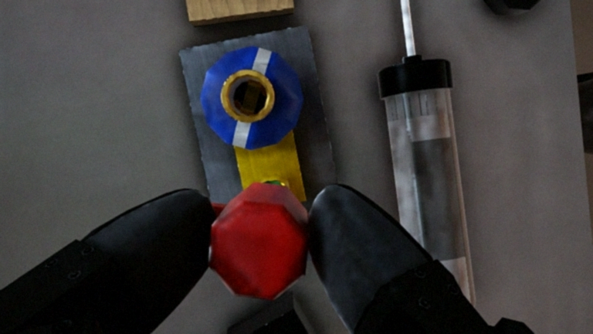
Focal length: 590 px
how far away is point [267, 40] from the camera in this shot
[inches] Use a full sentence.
Measured from the camera, point [267, 40] is 12 inches away.
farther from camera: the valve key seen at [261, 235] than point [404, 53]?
No
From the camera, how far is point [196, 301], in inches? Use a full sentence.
Point [196, 301] is at a depth of 14 inches.
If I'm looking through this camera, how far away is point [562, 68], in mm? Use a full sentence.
The depth of point [562, 68] is 341 millimeters.
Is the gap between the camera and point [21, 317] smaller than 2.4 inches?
No
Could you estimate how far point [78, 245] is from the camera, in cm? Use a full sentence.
The z-distance from the camera to point [78, 245] is 12 centimeters.
